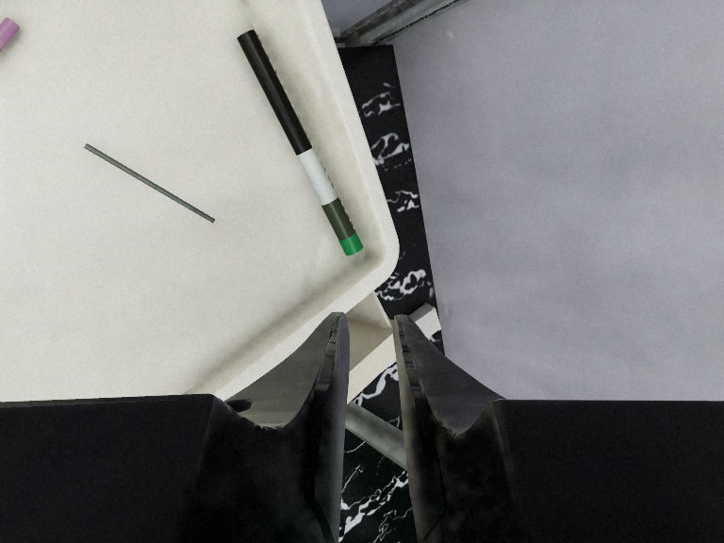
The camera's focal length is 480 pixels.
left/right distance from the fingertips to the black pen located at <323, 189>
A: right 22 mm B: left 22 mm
B

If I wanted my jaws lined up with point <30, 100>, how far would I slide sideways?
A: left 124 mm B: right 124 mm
A

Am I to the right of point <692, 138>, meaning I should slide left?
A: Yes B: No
B

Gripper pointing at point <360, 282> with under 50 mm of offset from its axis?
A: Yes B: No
B

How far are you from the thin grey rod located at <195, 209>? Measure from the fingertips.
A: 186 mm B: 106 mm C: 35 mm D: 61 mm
B

